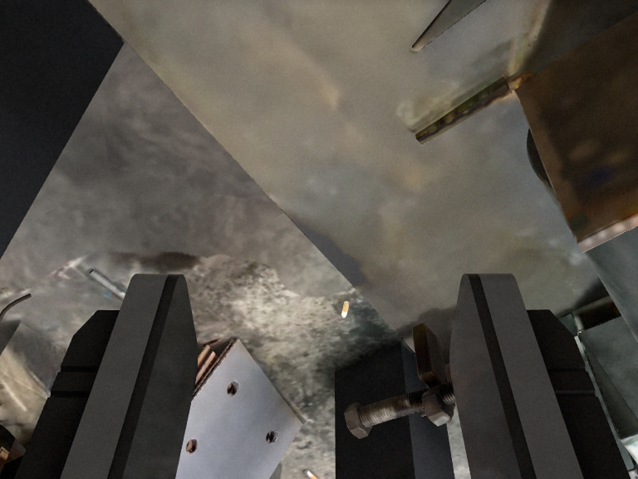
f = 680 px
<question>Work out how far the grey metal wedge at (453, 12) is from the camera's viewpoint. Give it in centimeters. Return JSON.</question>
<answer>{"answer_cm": 37}</answer>
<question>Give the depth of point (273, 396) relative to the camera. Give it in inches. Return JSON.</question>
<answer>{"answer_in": 50}</answer>
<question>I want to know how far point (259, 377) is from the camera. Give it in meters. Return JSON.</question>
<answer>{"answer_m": 1.23}</answer>
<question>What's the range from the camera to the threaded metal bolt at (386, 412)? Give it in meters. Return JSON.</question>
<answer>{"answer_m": 0.50}</answer>
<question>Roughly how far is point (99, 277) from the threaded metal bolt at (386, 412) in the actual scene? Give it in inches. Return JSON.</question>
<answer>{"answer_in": 28}</answer>
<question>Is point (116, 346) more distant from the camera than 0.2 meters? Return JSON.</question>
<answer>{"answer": false}</answer>
